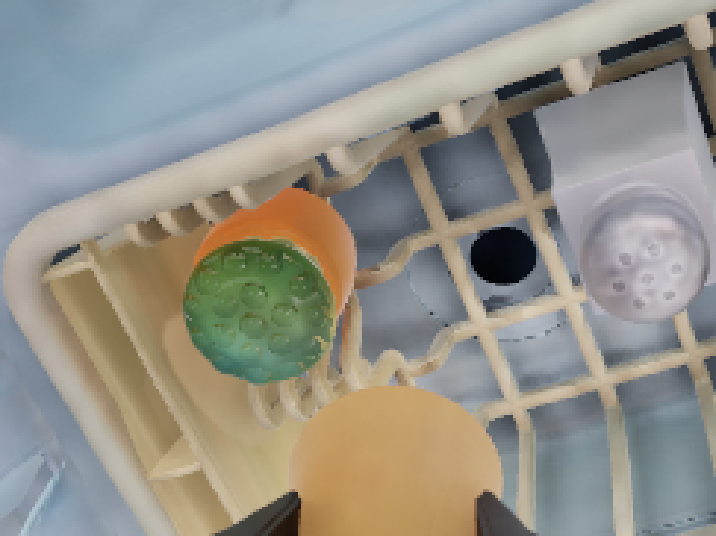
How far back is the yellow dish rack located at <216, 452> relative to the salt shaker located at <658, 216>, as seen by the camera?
6.5 cm.

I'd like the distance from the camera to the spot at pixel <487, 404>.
30.7 cm.

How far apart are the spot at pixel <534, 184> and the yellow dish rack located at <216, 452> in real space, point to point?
10.4 cm.

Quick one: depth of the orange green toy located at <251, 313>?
23.8 cm.

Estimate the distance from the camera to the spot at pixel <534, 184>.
28.7 cm.

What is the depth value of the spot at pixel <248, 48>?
25.7 cm.

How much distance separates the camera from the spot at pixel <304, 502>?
17.5 cm.

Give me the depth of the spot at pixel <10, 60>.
26.4 cm.

